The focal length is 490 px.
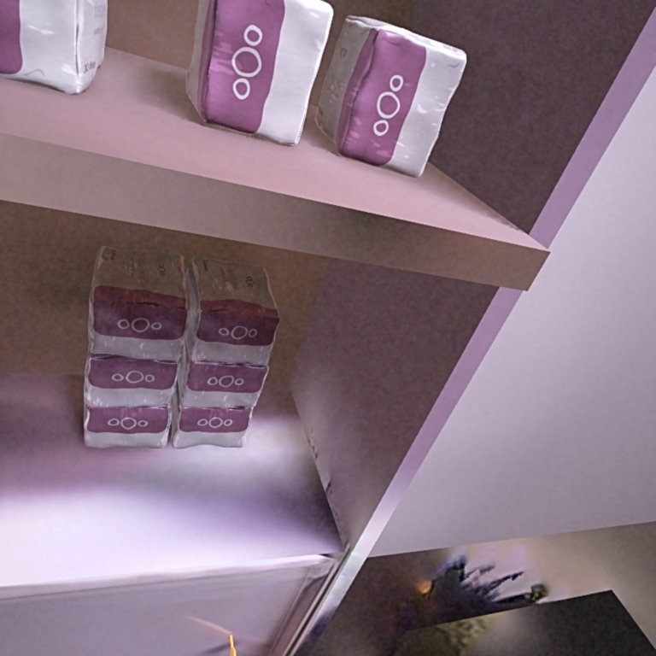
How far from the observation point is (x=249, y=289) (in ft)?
1.545

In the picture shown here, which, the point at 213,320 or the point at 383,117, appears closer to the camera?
the point at 383,117

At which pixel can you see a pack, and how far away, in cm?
(395, 66), 28.3 cm

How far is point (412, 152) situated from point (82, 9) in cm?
19.2

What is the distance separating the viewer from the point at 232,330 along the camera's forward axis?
439mm

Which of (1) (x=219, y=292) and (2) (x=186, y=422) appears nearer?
(1) (x=219, y=292)

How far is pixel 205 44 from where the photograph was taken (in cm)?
25.7

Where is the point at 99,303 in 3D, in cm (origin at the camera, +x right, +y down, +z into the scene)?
(-18.0, -1.9, 38.7)

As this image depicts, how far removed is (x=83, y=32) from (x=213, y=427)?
36.4 cm

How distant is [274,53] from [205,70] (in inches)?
1.46

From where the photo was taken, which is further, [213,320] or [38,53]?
[213,320]

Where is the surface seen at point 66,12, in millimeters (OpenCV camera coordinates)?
(-120, -145, 225)

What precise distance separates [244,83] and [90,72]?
0.262 feet

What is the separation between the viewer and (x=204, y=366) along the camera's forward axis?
45.4 cm

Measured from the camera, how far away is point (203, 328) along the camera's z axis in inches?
16.98

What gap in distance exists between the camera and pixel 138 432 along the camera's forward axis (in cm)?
47.9

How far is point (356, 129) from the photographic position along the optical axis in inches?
11.76

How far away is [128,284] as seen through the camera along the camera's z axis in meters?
0.416
